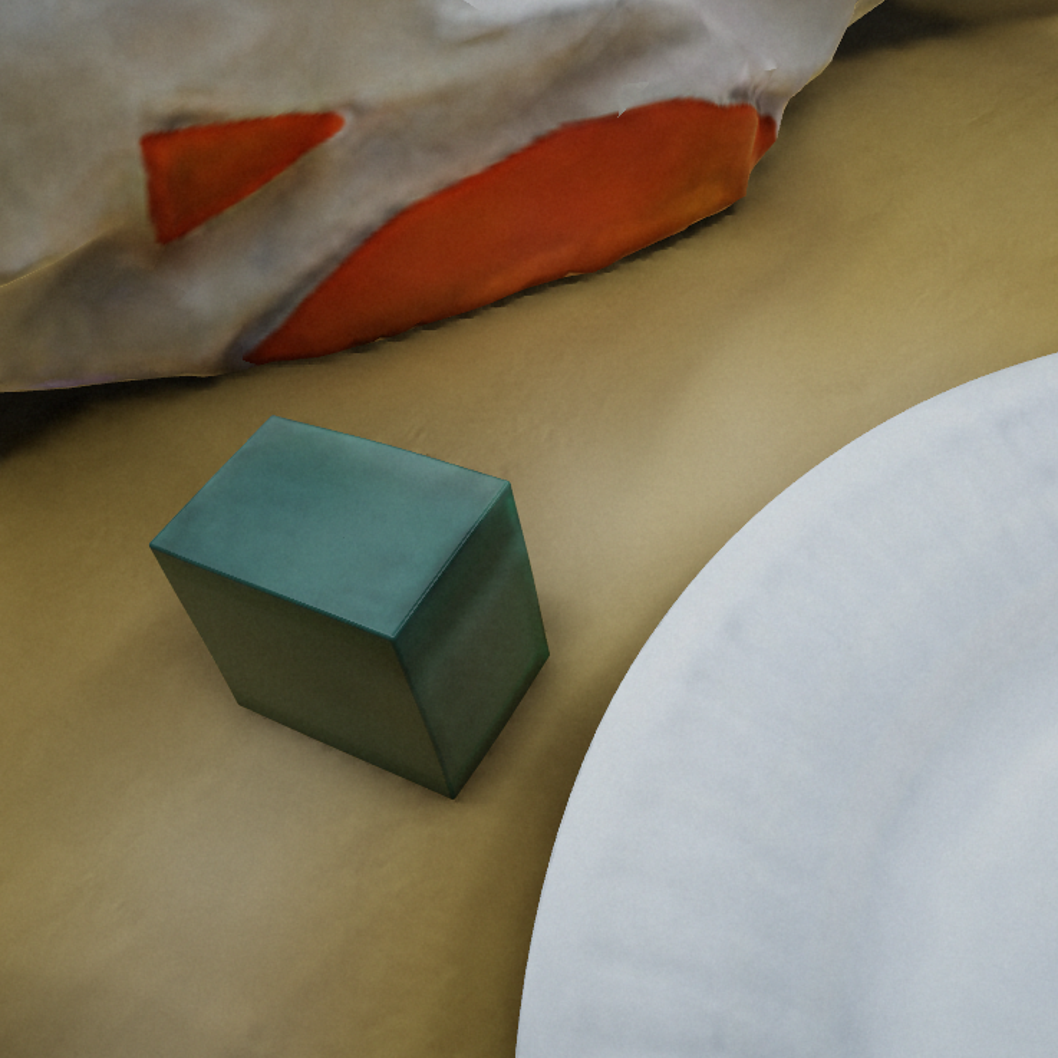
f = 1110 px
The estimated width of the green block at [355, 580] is 5.5 centimeters.
